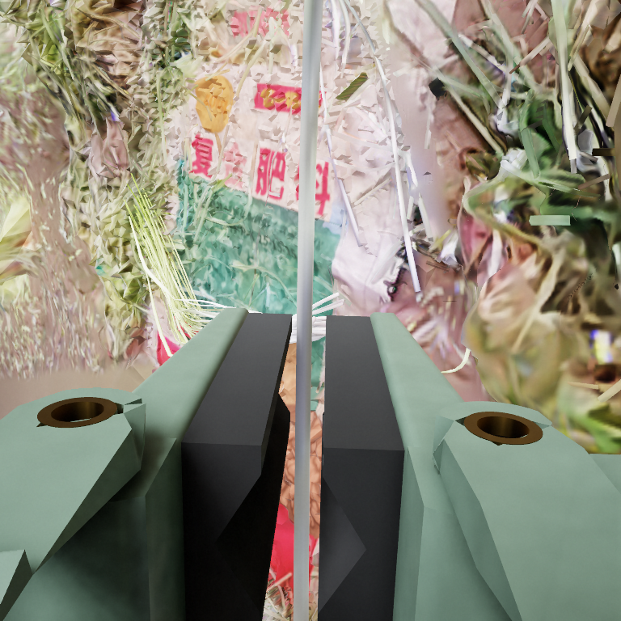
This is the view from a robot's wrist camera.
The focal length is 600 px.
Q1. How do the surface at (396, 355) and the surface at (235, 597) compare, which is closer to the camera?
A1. The surface at (235, 597).

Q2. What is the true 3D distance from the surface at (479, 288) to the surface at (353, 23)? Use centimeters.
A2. 33.0 centimetres.

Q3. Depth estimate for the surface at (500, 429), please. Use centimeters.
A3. 5.0 centimetres.

